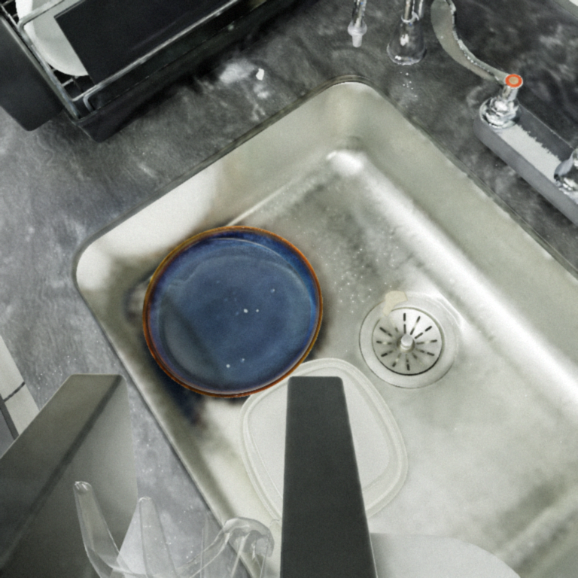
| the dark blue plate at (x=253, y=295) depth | 66.5 centimeters |
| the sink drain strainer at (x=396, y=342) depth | 67.0 centimeters |
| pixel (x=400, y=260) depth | 68.3 centimeters |
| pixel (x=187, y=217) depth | 65.4 centimeters |
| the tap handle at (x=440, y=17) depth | 51.3 centimeters |
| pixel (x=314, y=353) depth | 65.3 centimeters |
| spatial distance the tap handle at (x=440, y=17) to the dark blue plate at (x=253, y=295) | 35.9 centimeters |
